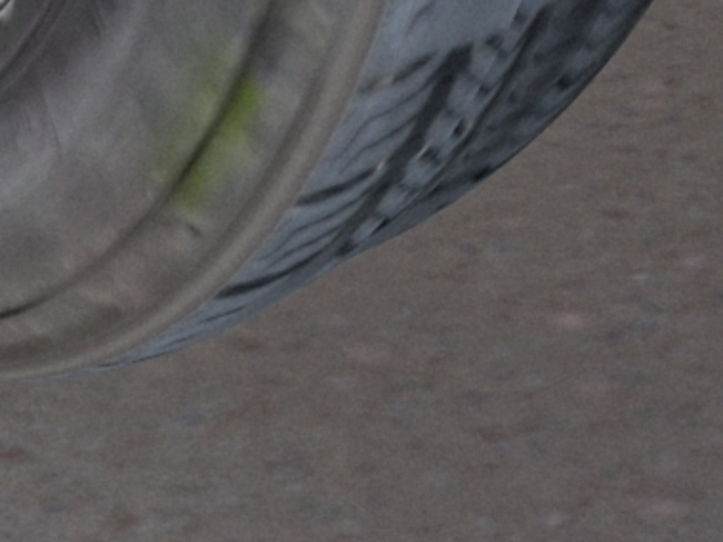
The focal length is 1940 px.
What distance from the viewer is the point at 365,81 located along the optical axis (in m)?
0.55

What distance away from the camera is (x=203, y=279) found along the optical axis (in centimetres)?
62.0

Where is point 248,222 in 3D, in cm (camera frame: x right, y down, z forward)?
(-3.4, -1.5, 59.5)

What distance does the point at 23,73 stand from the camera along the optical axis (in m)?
0.63

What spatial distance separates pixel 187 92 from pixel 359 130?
0.05 metres

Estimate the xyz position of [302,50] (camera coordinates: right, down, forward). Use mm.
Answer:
(-17, -62, 546)

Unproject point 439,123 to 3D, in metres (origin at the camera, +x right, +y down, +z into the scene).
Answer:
(0.024, -0.045, 0.596)

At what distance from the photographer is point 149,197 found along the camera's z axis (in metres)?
0.60

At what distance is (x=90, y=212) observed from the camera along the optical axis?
2.035 feet

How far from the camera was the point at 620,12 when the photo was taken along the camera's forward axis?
0.65 m

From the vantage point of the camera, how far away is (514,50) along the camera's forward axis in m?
0.60

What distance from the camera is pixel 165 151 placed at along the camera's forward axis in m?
0.59

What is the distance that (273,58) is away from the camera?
550 mm
